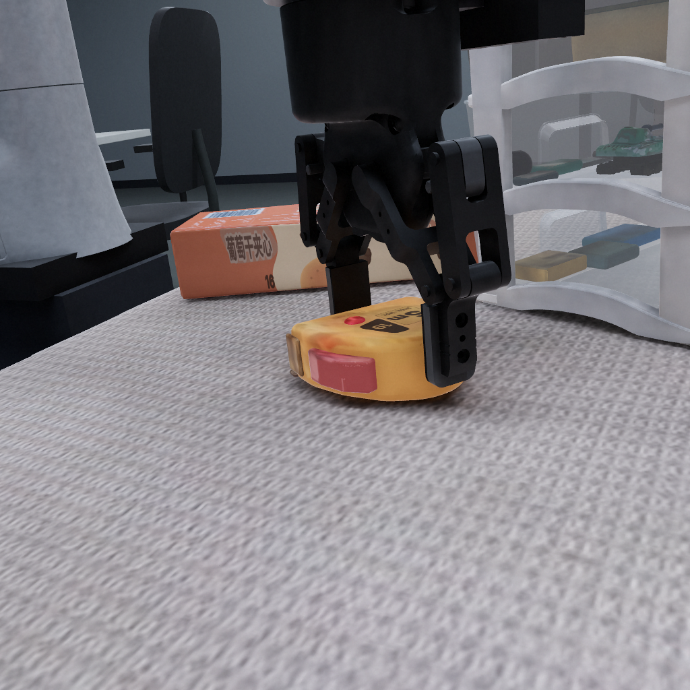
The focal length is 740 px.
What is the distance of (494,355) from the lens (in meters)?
0.39

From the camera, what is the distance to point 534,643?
19.6cm

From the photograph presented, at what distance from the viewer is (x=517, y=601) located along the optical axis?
21.2cm

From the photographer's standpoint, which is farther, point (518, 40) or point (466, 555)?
point (518, 40)

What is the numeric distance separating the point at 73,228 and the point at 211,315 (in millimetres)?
204

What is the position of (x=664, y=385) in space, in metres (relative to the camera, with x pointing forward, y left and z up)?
(0.334, -0.144, -0.018)

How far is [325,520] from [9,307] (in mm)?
486

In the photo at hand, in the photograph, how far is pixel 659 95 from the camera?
0.34 m

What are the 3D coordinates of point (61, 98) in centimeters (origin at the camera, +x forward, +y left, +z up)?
(62.1, 23.6, 20.5)

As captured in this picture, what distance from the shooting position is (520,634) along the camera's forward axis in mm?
200

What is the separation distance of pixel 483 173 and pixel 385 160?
0.05 metres

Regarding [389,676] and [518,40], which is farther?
[518,40]

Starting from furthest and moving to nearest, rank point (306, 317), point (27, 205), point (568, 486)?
point (27, 205) → point (306, 317) → point (568, 486)

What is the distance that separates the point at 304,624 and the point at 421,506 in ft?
0.22

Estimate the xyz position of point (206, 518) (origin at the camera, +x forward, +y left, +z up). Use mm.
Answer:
(271, 50, -63)

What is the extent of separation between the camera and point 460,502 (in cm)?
26.3

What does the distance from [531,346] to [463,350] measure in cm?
9.4

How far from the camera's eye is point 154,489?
0.967 feet

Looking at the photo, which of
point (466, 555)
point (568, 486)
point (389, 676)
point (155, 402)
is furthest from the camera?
point (155, 402)

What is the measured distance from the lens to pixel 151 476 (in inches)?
11.99

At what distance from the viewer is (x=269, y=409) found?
0.35 metres

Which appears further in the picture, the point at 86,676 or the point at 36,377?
the point at 36,377

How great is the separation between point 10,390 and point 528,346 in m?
0.28
